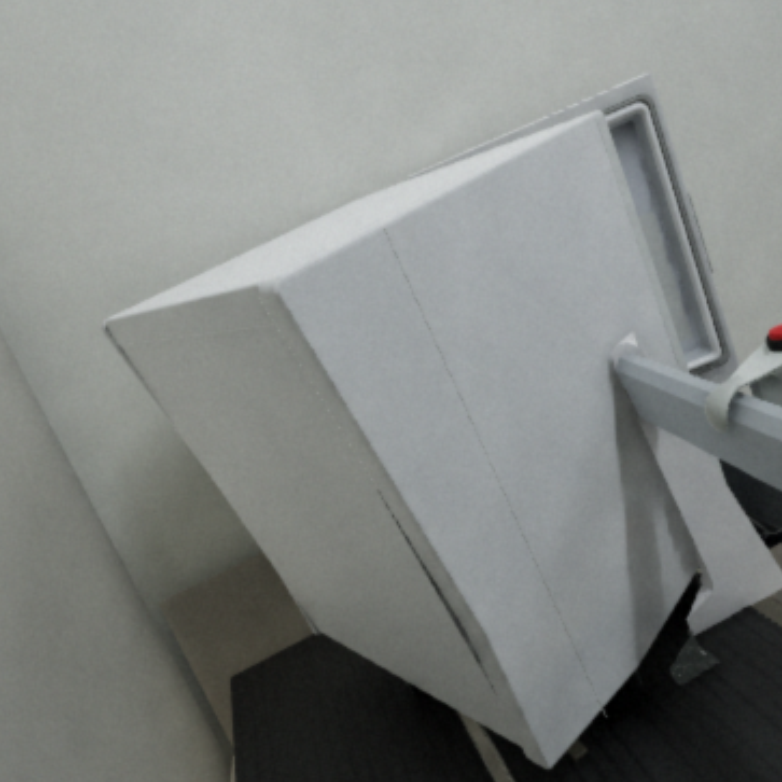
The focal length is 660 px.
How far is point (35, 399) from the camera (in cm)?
66.7
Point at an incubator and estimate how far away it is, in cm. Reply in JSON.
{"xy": [356, 442], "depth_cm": 35.3}
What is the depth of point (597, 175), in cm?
49.0
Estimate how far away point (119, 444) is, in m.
0.704
